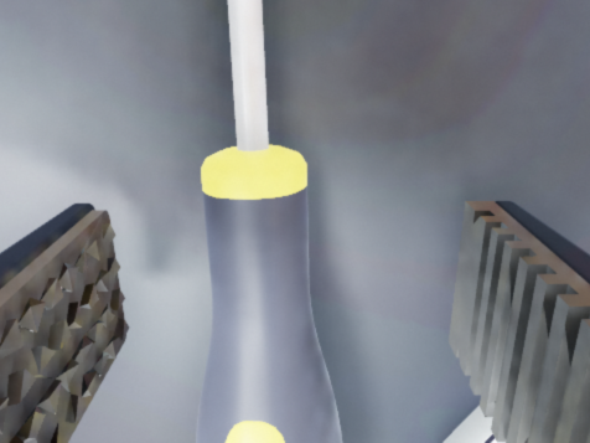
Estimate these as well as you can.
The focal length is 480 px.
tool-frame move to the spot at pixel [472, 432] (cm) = right: 4, down: 4 and forward: 1
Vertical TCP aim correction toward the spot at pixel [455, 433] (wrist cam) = down
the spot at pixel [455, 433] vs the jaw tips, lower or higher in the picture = lower
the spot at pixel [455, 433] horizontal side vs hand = right
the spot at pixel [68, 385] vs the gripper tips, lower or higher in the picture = lower
